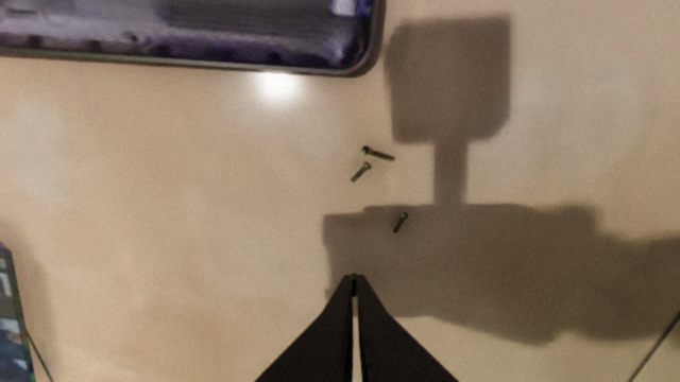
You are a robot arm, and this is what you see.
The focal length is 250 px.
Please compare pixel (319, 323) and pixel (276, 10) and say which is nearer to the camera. Pixel (319, 323).
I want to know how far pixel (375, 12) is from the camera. 85 millimetres.
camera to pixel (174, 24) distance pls 94 millimetres.
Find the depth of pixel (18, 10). 92 millimetres.
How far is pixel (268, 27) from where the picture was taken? 94 millimetres.
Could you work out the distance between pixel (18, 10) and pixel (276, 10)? 93 millimetres.
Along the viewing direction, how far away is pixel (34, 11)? 92 millimetres.
